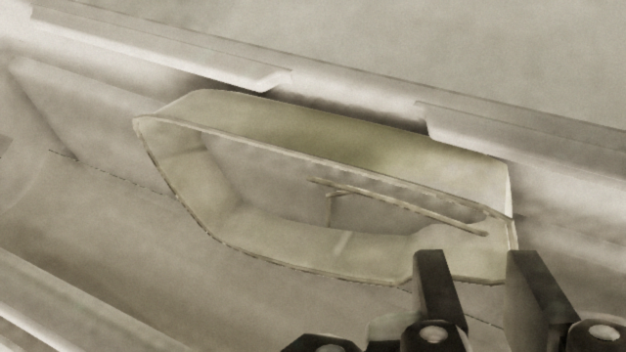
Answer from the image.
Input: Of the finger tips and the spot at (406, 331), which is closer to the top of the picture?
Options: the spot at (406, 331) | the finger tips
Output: the finger tips
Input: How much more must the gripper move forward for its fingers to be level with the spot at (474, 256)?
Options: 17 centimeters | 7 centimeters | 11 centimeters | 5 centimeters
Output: 5 centimeters
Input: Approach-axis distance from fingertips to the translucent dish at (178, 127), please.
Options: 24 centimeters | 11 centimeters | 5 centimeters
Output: 11 centimeters
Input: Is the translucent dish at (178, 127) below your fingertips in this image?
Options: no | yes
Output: no
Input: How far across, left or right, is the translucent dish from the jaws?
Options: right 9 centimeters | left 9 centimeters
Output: left 9 centimeters
